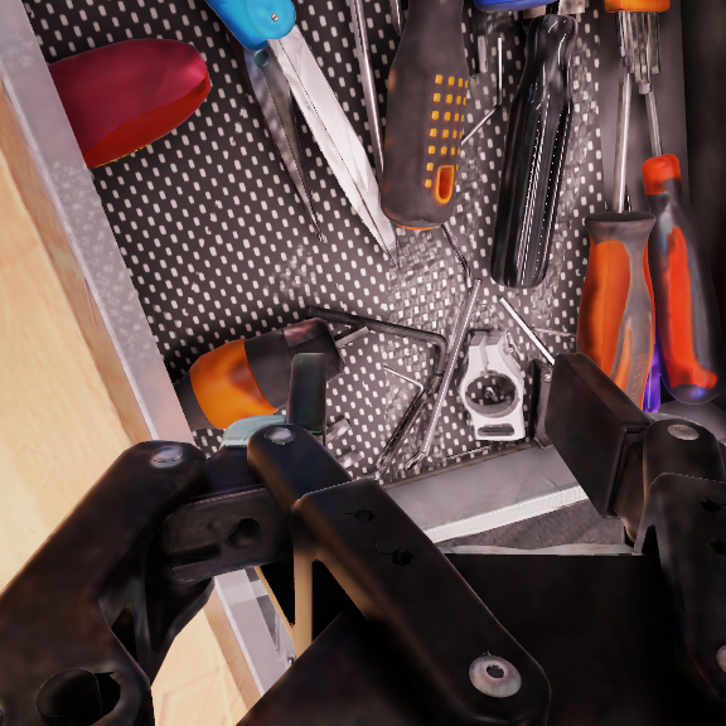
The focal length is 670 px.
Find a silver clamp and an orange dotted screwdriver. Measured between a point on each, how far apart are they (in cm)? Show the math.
Silver clamp: pixel (479, 358), depth ≈ 30.8 cm
Orange dotted screwdriver: pixel (412, 173), depth ≈ 25.9 cm
Gap across the image ≈ 7.9 cm
Depth gap = 30.8 − 25.9 = 4.9 cm
Straight-line distance = √(gap across the image² + depth gap²) = √(7.9² + 4.9²) = 9.3 cm
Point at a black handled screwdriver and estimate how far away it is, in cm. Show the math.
Location: (528, 159)
Edges: (505, 139), (566, 149)
Size in the image = √((566 − 505)² + (149 − 139)²) = 62 px
Real size ≈ 2.6 cm
Depth = focal length × real size / size in the image = 670 × 2.6 / 62 = 28.1 cm
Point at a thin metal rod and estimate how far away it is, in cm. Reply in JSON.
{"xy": [378, 149], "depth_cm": 27.1}
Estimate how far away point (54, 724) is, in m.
0.063
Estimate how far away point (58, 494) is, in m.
0.189
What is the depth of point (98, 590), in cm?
8.0
